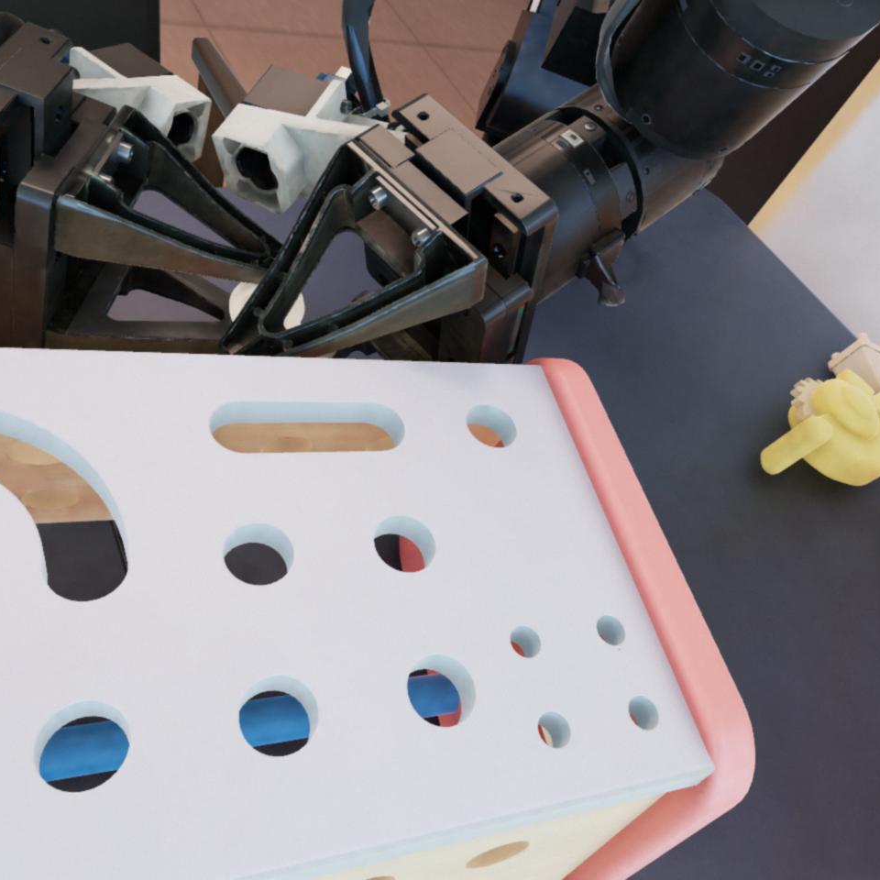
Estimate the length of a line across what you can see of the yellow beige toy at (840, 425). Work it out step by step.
Real size ≈ 7.9 cm
Edges: (805, 379), (879, 476)
Size in pixels = √((879 - 805)² + (476 - 379)²) = 122 px
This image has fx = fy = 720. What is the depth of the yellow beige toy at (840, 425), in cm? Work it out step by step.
Depth = focal length · real size / size in pixels = 720 · 7.9 / 122 = 46.6 cm
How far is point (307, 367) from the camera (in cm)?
19.9
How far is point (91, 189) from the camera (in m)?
0.217
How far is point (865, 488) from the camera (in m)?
0.496
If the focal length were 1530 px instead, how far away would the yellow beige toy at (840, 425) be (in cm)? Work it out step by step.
Depth = focal length · real size / size in pixels = 1530 · 7.9 / 122 = 99.1 cm
